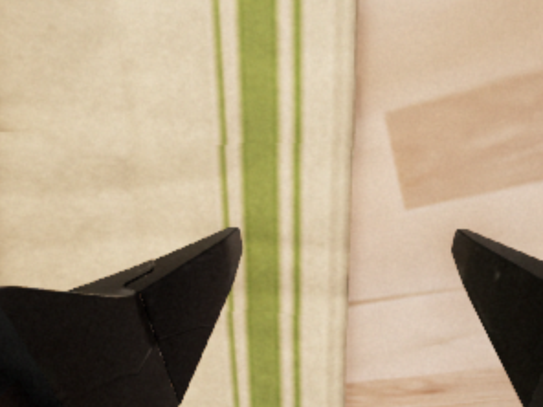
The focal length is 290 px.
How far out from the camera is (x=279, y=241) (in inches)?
5.86

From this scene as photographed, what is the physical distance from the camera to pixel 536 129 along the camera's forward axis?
0.102 metres

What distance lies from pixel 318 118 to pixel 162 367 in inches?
4.28

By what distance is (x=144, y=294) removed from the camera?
0.228ft

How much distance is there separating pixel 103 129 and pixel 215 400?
16.0 cm

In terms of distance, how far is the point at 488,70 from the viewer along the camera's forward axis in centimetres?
10.7

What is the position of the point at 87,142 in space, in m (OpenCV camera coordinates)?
(-0.086, -0.030, 0.174)

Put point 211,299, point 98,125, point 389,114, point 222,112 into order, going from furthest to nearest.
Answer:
1. point 98,125
2. point 222,112
3. point 389,114
4. point 211,299

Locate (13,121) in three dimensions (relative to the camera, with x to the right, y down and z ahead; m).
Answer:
(-0.117, -0.038, 0.177)

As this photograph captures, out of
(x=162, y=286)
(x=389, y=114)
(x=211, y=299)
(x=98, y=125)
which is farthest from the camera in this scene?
(x=98, y=125)

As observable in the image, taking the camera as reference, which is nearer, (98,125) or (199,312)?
(199,312)

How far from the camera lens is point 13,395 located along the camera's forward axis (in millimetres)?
52

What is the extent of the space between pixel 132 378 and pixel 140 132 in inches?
5.13

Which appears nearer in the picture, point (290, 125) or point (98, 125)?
point (290, 125)

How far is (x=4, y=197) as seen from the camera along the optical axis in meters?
0.175

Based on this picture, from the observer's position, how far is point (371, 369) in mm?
143

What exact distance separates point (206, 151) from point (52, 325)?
11.4 centimetres

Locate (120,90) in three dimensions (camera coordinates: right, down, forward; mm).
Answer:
(-69, -55, 170)

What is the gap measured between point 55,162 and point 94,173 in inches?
0.64

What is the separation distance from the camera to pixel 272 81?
140mm

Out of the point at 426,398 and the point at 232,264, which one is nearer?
the point at 232,264

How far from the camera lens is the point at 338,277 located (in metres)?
0.139

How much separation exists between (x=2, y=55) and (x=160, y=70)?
0.235ft
